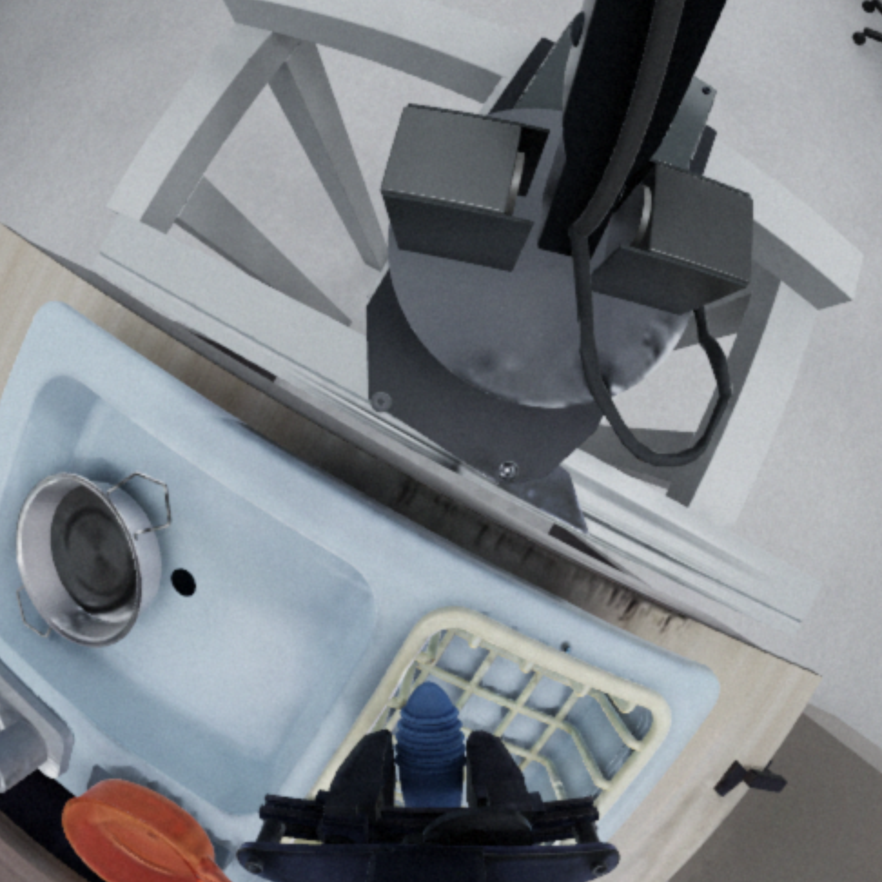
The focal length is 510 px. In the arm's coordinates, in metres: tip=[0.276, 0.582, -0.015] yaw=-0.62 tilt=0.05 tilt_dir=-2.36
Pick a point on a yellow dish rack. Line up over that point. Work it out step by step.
Yellow dish rack: at (619, 694)
Going straight down, the gripper lands at: (433, 664)
Offset right in the image: about 0.081 m
Offset up in the image: about 0.006 m, after correcting for the viewing angle (in raw pixels, the point is below the landing spot)
Image right, in the arm's axes = (cos(yaw), sin(yaw)) = (cos(-0.62), sin(-0.62)) = (0.814, -0.581)
Image up, in the arm's axes = (-sin(yaw), cos(yaw)) = (0.581, 0.814)
Move = offset right * image right + offset up * image up = 0.081 * (0.814, -0.581) + 0.006 * (0.581, 0.814) = (0.069, -0.042) m
Goal = tip + move = (0.276, 0.582) + (0.069, -0.042) = (0.345, 0.540) m
Length of the move = sqrt(0.069^2 + (-0.042)^2) = 0.081 m
Lined up already (within 0.02 m)? 0.081 >= 0.02, so no
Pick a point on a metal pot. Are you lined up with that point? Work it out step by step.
Metal pot: at (89, 592)
Going straight down, the gripper lands at: (433, 664)
Offset right in the image: about -0.206 m
Offset up in the image: about 0.020 m
Image right, in the arm's axes = (cos(yaw), sin(yaw)) = (cos(-0.62), sin(-0.62)) = (0.814, -0.581)
Image up, in the arm's axes = (-sin(yaw), cos(yaw)) = (0.581, 0.814)
Move = offset right * image right + offset up * image up = -0.206 * (0.814, -0.581) + 0.020 * (0.581, 0.814) = (-0.156, 0.136) m
Goal = tip + move = (0.276, 0.582) + (-0.156, 0.136) = (0.120, 0.718) m
Length of the move = sqrt((-0.156)^2 + 0.136^2) = 0.207 m
Lined up (within 0.02 m)? 0.207 >= 0.02, so no
